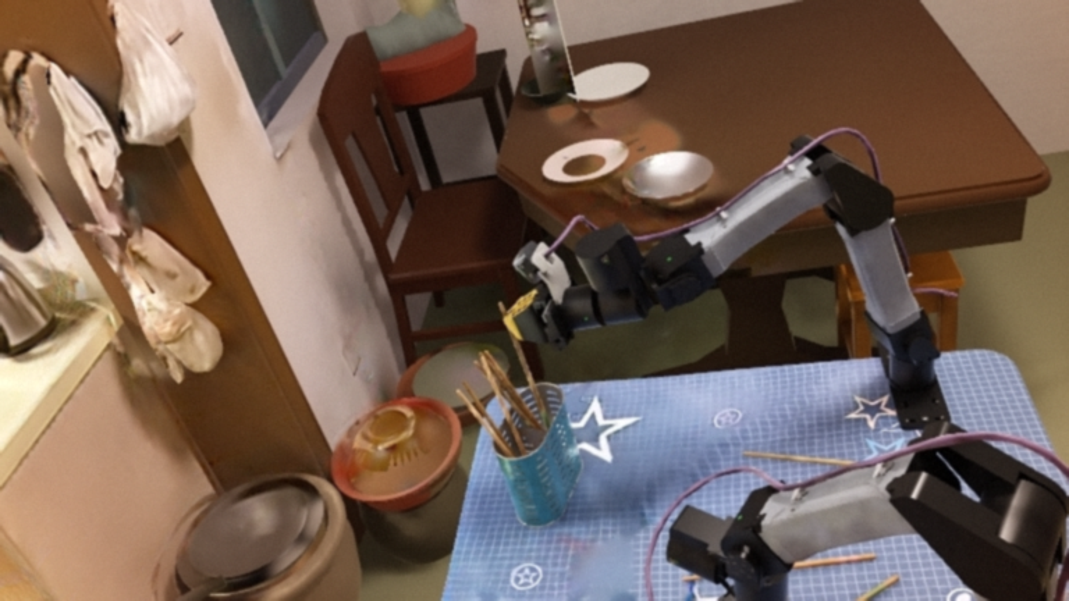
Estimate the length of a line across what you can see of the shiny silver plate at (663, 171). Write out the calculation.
Real size ≈ 19.7 cm
Edge pixels: (622, 181), (712, 169)
Size in the image = √((712 − 622)² + (181 − 169)²) = 91 px
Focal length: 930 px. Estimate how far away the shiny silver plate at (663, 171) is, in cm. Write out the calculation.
Distance from the camera = focal length × real size ÷ size in the image = 930 × 19.7 ÷ 91 = 201.3 cm
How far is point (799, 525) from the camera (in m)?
0.852
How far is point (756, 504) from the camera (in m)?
0.920
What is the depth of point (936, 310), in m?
2.115
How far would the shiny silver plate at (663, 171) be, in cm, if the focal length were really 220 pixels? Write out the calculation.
Distance from the camera = focal length × real size ÷ size in the image = 220 × 19.7 ÷ 91 = 47.6 cm
